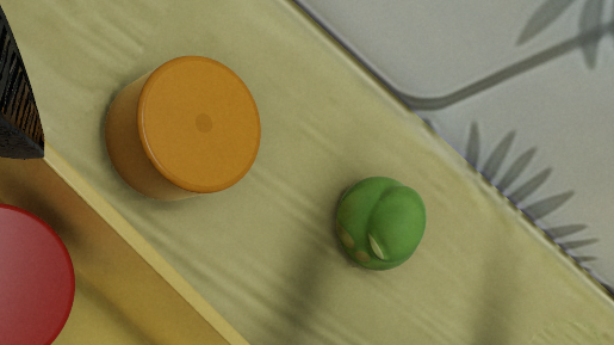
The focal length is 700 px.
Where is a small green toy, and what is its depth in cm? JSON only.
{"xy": [376, 236], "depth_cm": 32.9}
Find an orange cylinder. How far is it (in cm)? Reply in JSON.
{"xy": [160, 129], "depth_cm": 26.2}
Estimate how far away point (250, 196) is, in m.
0.325
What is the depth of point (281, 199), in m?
0.335
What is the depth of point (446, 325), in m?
0.388
